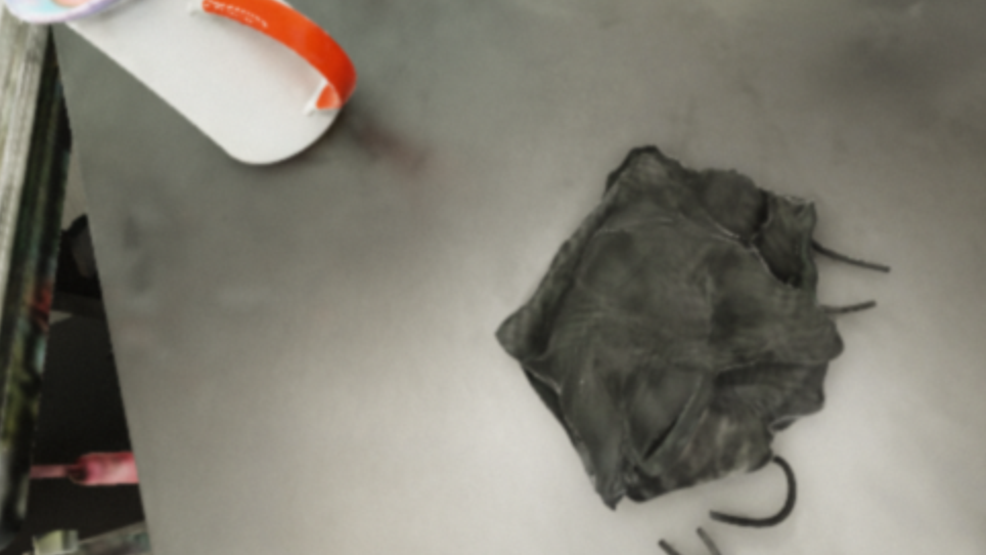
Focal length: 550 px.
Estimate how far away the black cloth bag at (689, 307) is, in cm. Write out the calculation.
Real span ≈ 14.0 cm
Edges: (609, 507), (743, 174)
Span in pixels = √((743 − 609)² + (507 − 174)²) = 359 px
Distance from the camera = focal length × real span / span in pixels = 550 × 14.0 / 359 = 21.4 cm
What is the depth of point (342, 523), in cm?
23.4
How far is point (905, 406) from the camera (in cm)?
20.1
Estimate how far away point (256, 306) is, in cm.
28.7
